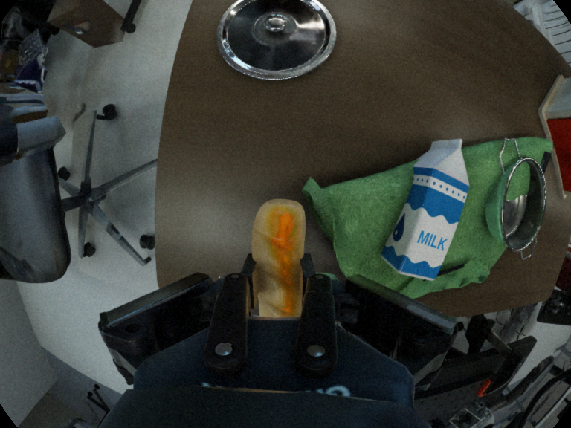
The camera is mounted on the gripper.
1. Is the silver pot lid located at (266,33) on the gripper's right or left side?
Confirmed: left.
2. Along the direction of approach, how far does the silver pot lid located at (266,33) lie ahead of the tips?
It's 2.3 cm.
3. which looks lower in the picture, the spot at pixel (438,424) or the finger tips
In the picture, the spot at pixel (438,424) appears lower than the finger tips.
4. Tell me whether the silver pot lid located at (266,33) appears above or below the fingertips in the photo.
The silver pot lid located at (266,33) appears above the fingertips in the photo.
